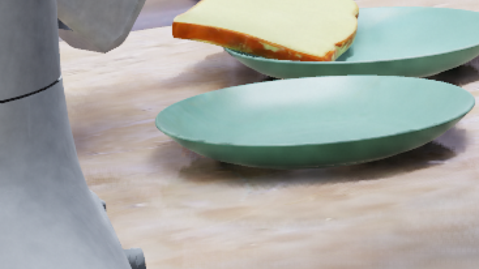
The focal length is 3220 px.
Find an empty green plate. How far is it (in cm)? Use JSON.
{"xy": [296, 106], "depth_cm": 185.9}
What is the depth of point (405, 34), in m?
2.060
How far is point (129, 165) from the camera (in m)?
1.776
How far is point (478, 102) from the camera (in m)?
1.885
